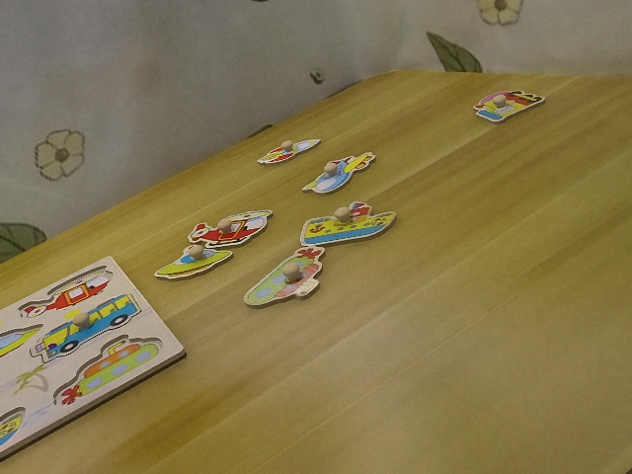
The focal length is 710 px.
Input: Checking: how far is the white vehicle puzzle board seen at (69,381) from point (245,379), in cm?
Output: 12.6 centimetres.
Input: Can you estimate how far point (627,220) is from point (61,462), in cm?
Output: 34.4 centimetres.
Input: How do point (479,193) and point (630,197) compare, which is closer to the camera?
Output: Point (630,197).
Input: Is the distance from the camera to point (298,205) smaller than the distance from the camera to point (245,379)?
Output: No.
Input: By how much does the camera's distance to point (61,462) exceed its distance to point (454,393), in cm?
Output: 5.2 centimetres.
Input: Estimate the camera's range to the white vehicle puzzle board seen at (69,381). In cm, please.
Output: 44.2 centimetres.
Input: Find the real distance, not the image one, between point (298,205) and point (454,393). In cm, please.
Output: 28.6 centimetres.
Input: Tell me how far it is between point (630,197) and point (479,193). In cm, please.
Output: 10.3 centimetres.
